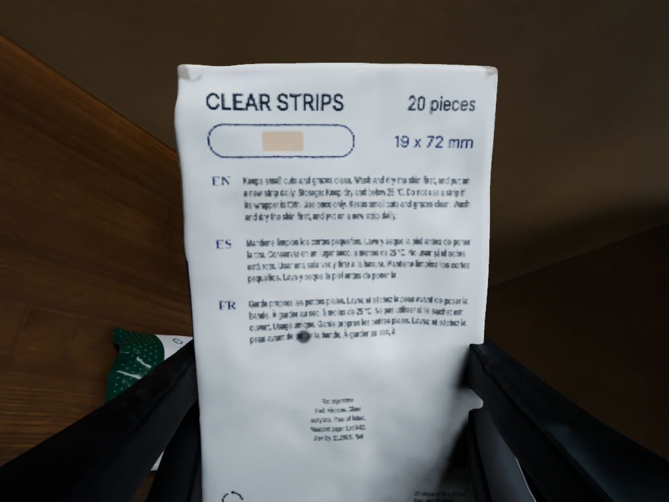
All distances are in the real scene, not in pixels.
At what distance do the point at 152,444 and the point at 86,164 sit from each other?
43.7 cm

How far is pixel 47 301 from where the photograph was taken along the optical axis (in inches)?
12.39

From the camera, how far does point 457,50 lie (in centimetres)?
44.6

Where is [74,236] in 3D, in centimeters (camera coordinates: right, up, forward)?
(-25.3, 1.4, 35.8)

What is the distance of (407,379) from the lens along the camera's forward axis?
0.084 metres

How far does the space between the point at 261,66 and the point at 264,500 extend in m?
0.094

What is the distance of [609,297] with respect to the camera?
858mm

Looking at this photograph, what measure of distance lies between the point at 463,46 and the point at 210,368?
48.7cm

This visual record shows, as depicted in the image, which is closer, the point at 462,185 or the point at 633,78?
the point at 462,185

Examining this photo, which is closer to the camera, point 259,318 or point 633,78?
point 259,318

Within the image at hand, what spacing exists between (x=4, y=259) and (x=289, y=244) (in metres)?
0.342

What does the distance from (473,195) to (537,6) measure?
46.5cm

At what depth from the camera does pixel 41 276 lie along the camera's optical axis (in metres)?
0.319

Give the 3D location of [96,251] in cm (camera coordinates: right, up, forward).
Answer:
(-23.9, 0.0, 37.0)

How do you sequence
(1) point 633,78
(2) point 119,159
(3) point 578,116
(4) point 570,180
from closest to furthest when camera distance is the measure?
(2) point 119,159, (1) point 633,78, (3) point 578,116, (4) point 570,180

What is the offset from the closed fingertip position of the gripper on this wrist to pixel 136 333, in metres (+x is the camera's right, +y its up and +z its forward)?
(-0.197, -0.055, 0.267)

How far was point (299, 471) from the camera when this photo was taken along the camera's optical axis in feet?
0.279

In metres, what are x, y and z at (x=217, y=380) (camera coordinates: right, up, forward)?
(-0.025, -0.028, 0.080)

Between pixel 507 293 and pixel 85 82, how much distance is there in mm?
1017

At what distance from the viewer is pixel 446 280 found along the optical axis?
0.081 metres

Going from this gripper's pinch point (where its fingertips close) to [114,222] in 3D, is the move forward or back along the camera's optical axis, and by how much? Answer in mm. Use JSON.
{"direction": "forward", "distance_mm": 302}

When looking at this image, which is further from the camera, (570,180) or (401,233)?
(570,180)

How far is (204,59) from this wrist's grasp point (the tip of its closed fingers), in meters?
0.440

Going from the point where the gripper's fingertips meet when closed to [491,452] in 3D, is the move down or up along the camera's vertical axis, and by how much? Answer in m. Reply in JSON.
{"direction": "down", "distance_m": 0.017}

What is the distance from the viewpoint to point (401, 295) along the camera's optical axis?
83 mm

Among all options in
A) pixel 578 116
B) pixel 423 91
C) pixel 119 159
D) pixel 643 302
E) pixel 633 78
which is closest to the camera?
pixel 423 91

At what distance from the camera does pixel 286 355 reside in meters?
0.082
